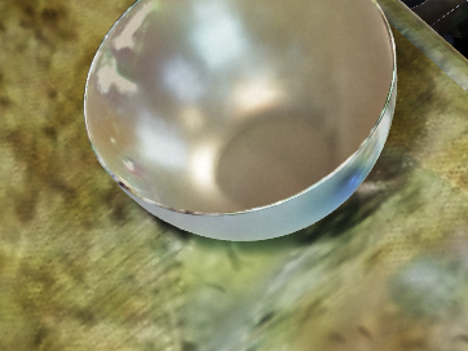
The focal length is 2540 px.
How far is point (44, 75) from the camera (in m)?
1.043
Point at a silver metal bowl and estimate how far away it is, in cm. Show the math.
Position in the image: (220, 128)
Endpoints: (84, 120), (391, 120)
Size in the image = 391 - 84 = 307 px
Actual size ~ 12.1 cm
Distance from the camera = focal length * actual size / size in the image = 2540 * 12.1 / 307 = 100.1 cm
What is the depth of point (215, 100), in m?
1.012
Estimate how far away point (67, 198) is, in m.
1.013
